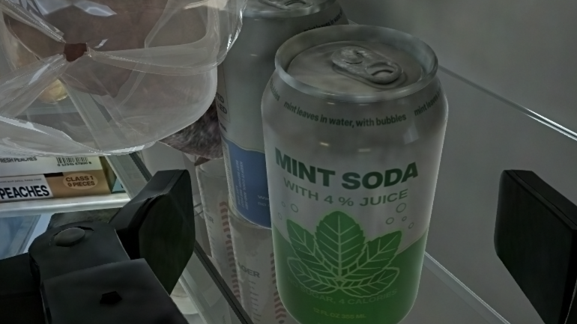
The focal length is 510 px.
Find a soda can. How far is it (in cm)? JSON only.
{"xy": [374, 172], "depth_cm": 15.9}
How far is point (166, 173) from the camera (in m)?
0.116
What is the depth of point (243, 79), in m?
0.216
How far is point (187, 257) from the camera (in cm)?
12.0
